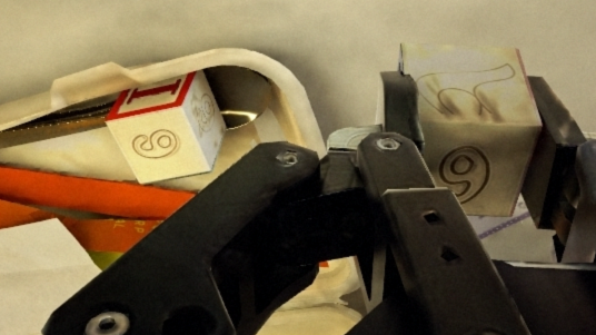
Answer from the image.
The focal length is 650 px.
the beige takeout container @ (119, 78) L/R of the jaws	Left.
the beige takeout container @ (119, 78) forward offset from the jaw tips along the gripper's axis	6.1 cm.
